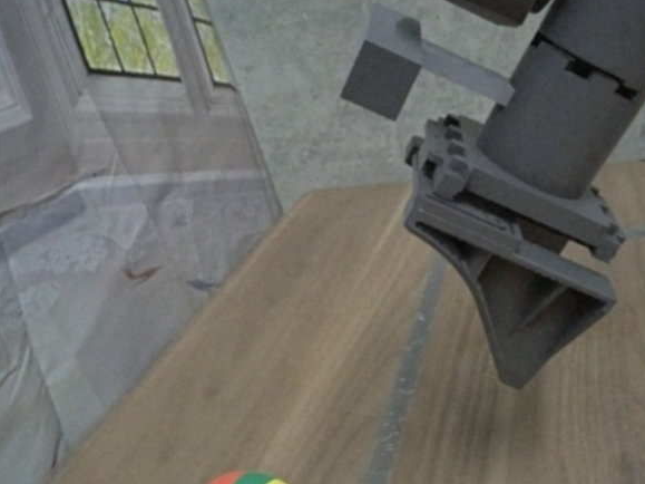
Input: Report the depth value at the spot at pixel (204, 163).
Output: 32.3 in.
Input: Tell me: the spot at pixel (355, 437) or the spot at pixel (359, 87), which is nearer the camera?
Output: The spot at pixel (359, 87).
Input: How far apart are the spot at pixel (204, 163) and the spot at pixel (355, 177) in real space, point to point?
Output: 11.8 in.
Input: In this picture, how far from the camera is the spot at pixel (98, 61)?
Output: 25.8 in.
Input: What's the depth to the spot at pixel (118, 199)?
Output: 25.8 in.
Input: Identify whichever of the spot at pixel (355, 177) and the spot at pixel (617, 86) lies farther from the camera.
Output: The spot at pixel (355, 177).
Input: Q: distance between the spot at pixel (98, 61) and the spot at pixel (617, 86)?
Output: 19.4 in.
